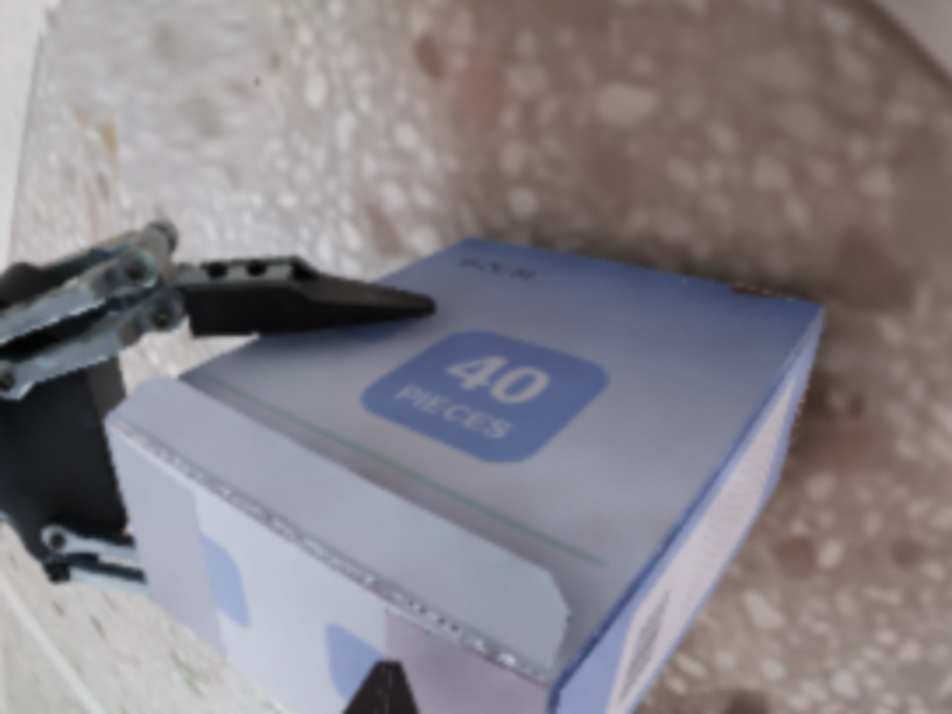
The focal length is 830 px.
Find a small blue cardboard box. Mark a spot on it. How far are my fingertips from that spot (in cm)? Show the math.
Where the fingertips would meet: at (391, 662), depth ≈ 12.7 cm
Small blue cardboard box: at (523, 474), depth ≈ 15.0 cm
Forward = object depth - fingertip depth = 15.0 - 12.7 = 2.3 cm
Right of the fingertips ≈ 2.3 cm
Down from the fingertips ≈ -2.8 cm
Total distance = √(forward² + right² + down²) = √(2.3² + 2.3² + (-2.8)²) = 4.3 cm
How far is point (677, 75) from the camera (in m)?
0.199
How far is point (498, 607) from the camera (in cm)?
12.1
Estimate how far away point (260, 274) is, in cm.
19.6
